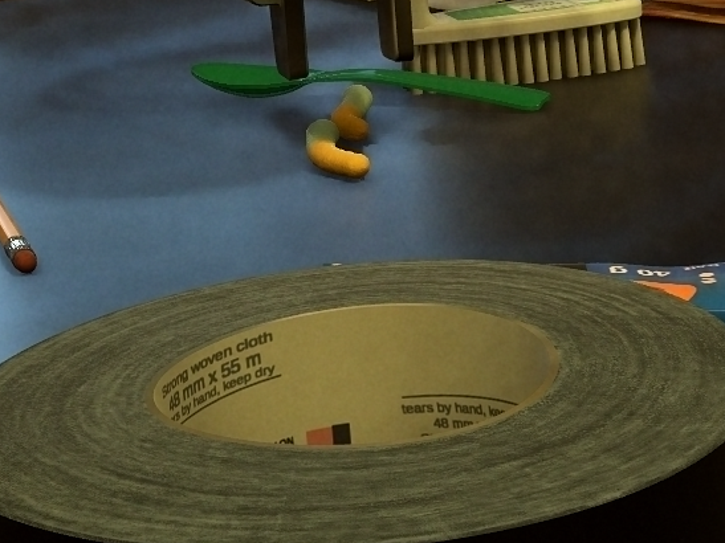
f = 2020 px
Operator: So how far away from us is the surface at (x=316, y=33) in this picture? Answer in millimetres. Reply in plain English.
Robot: Approximately 965 mm.
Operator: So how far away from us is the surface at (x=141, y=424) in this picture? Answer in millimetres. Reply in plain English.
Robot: Approximately 368 mm.
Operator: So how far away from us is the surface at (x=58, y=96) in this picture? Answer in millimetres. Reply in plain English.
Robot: Approximately 877 mm.
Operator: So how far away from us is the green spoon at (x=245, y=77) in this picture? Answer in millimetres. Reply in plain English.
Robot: Approximately 852 mm.
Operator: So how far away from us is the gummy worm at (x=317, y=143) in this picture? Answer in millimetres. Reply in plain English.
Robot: Approximately 723 mm.
